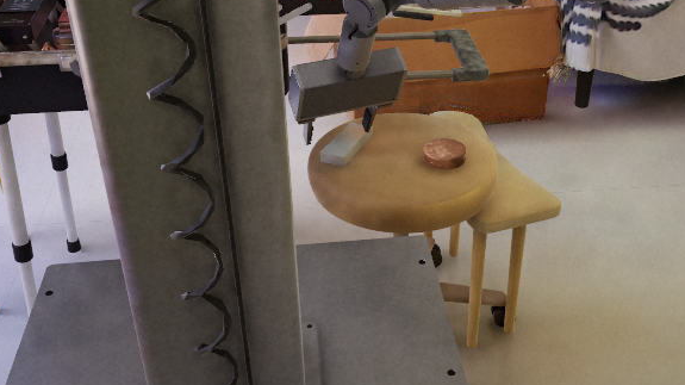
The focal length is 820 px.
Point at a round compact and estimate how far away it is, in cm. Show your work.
Location: (437, 157)
Edges: (422, 153), (465, 153)
Size in the image = 465 - 422 = 43 px
Real size ~ 7.0 cm
Distance from the camera = focal length * real size / size in the image = 820 * 7.0 / 43 = 133.5 cm
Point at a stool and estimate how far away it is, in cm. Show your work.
Location: (350, 191)
Edges: (307, 175), (497, 175)
Size in the image = 497 - 307 = 190 px
Real size ~ 31.4 cm
Distance from the camera = focal length * real size / size in the image = 820 * 31.4 / 190 = 135.5 cm
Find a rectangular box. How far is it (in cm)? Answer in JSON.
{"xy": [337, 150], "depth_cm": 136.3}
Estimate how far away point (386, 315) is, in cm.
101.6
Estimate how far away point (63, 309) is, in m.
1.022
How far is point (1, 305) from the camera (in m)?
1.651
